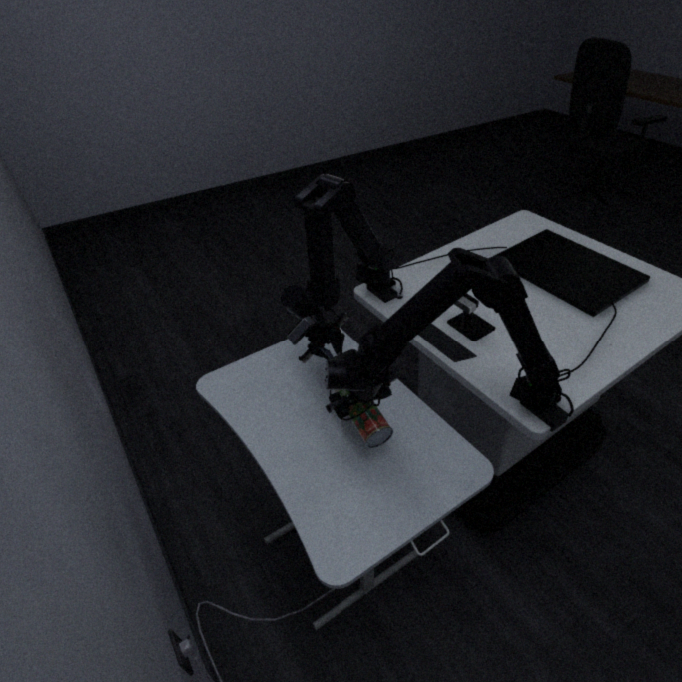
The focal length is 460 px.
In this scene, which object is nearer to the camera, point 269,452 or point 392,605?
point 269,452

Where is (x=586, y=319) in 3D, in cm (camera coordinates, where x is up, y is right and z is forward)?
(5.7, 67.4, 121.9)

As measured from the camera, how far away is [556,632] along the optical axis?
1270mm

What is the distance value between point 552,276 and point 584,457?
2.447 feet

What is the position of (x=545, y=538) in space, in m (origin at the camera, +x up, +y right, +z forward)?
(-0.695, 0.719, 1.502)

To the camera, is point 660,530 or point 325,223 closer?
point 325,223

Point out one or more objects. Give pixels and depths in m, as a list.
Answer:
- black rectangular panel (581,281): 1.312 m

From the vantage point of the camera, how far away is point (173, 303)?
2790 millimetres

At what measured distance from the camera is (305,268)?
9.912 feet

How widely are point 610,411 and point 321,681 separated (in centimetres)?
157.3

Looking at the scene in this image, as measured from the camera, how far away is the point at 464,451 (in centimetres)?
103.6

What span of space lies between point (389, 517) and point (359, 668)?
0.670 m

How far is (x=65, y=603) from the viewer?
1.888 ft

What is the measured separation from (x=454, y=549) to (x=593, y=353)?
2.705ft

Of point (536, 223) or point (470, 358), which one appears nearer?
point (470, 358)

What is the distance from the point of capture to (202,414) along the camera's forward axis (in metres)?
2.082

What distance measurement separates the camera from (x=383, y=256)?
1.301 metres

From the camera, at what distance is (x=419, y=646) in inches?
50.34
